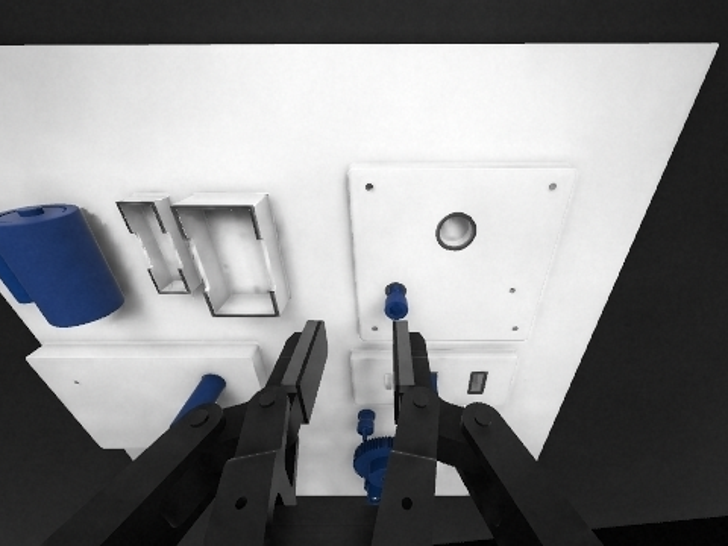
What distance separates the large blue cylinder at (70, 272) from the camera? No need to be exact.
It's about 0.17 m away.

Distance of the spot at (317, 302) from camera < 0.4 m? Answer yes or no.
yes

